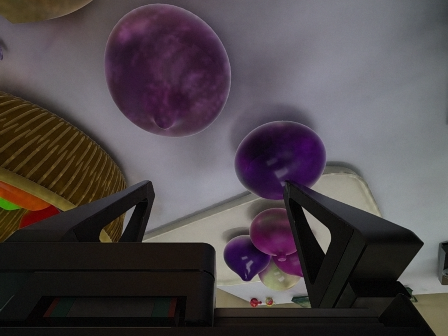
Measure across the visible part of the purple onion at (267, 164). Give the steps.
Physical size ~ 7.6 cm
Endpoints: (237, 177), (322, 141)
Size in the image = sqrt((322 - 237)**2 + (177 - 141)**2) = 92 px
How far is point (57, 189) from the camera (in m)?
0.16
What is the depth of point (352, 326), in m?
0.05
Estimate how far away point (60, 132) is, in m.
0.19
